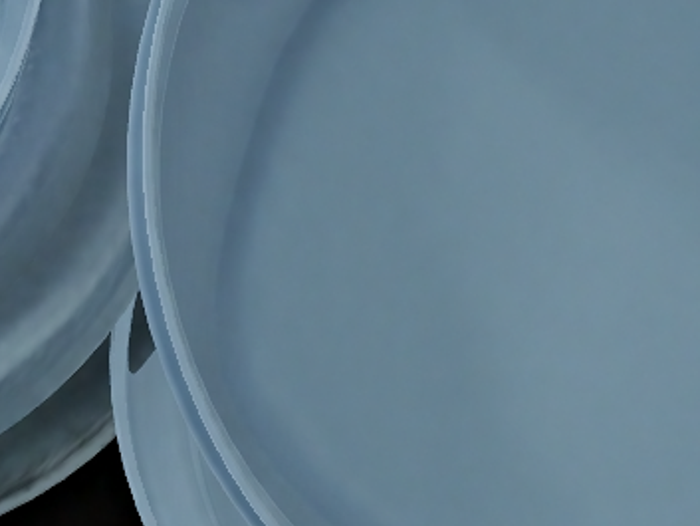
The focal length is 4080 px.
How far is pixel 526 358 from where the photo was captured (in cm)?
34.5

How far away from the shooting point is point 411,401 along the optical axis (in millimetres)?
340

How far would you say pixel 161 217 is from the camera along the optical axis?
0.34m

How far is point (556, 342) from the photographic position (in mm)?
346

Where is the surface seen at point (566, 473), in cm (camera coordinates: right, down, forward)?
(1.8, 1.8, 34.5)

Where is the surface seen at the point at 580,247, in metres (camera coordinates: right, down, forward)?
(0.020, -0.001, 0.348)

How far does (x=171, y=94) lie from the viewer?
33.6 cm

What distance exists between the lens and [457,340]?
342 mm

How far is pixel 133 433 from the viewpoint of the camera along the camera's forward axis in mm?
386

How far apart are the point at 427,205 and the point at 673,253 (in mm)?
24

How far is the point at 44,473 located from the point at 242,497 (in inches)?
2.91

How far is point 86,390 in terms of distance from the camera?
385 mm

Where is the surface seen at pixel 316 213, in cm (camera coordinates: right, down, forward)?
(-0.3, -0.4, 33.8)

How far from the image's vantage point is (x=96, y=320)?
37.8 centimetres

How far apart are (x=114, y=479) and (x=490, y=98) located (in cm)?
6.8
